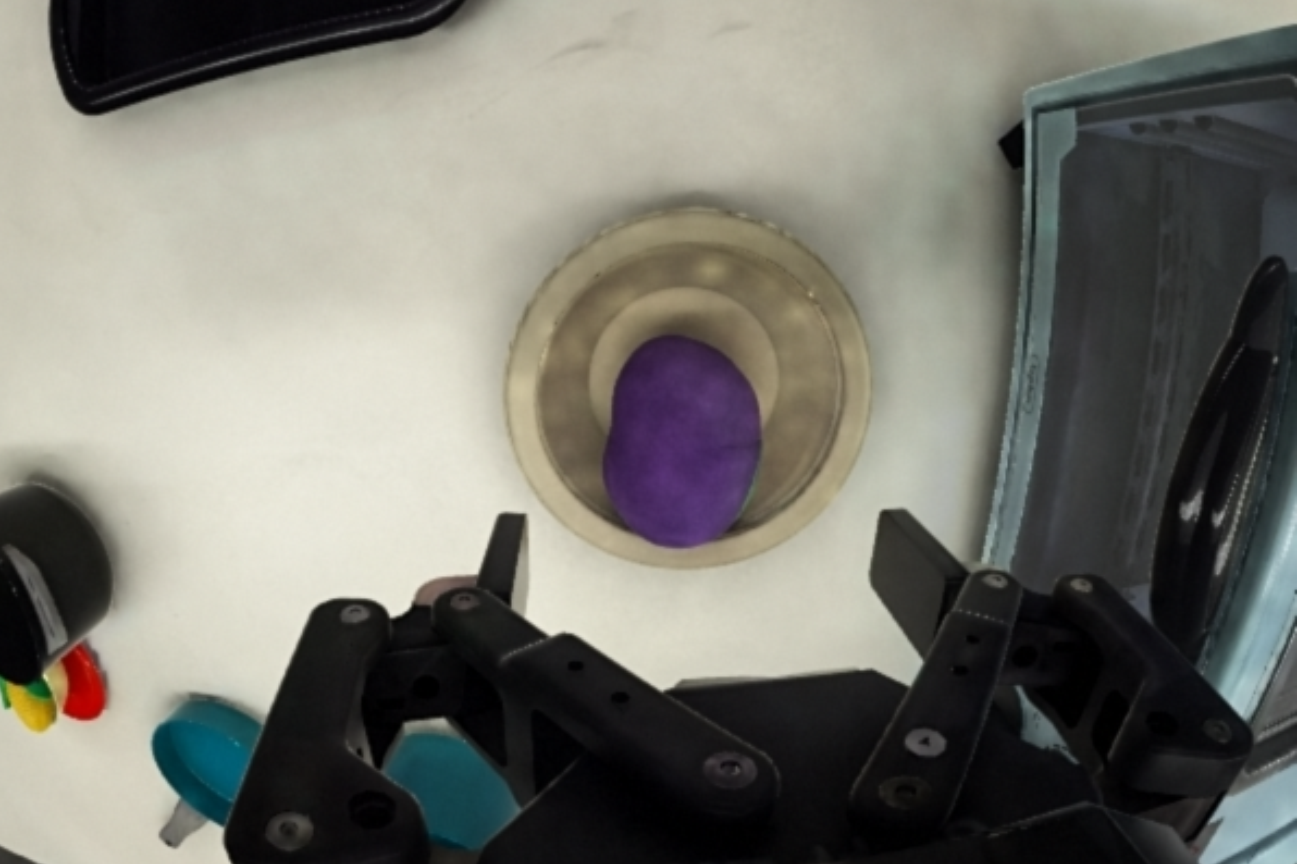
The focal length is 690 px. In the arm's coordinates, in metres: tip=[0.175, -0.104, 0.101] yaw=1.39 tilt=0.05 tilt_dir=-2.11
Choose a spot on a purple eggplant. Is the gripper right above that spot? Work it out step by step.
Purple eggplant: at (693, 453)
Going straight down, the gripper lands at: (672, 426)
Offset right in the picture ≈ 0.009 m
Offset up in the picture ≈ -0.010 m
Picture right, in the arm's axes = (cos(yaw), sin(yaw)) = (cos(1.39), sin(1.39)) = (0.180, 0.984)
Picture up, in the arm's axes = (-sin(yaw), cos(yaw)) = (-0.984, 0.180)
Move = offset right × picture right + offset up × picture up = 0.009 × (0.180, 0.984) + (-0.010) × (-0.984, 0.180) = (0.011, 0.007) m
New position = tip + move = (0.175, -0.104) + (0.011, 0.007) = (0.186, -0.097) m
Length of the move = √(0.011² + 0.007²) = 0.013 m
Lined up (within 0.02 m)? 0.013 < 0.02, so yes
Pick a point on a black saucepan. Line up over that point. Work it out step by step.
Black saucepan: at (29, 545)
Going straight down, the gripper lands at: (672, 426)
Offset right in the picture ≈ -0.348 m
Offset up in the picture ≈ -0.090 m
Picture right, in the arm's axes = (cos(yaw), sin(yaw)) = (cos(1.39), sin(1.39)) = (0.180, 0.984)
Picture up, in the arm's axes = (-sin(yaw), cos(yaw)) = (-0.984, 0.180)
Move = offset right × picture right + offset up × picture up = -0.348 × (0.180, 0.984) + (-0.090) × (-0.984, 0.180) = (0.026, -0.359) m
New position = tip + move = (0.175, -0.104) + (0.026, -0.359) = (0.201, -0.463) m
Length of the move = √(0.026² + (-0.359)²) = 0.360 m
Lined up to begin with (within 0.02 m)? 0.360 ≥ 0.02, so no
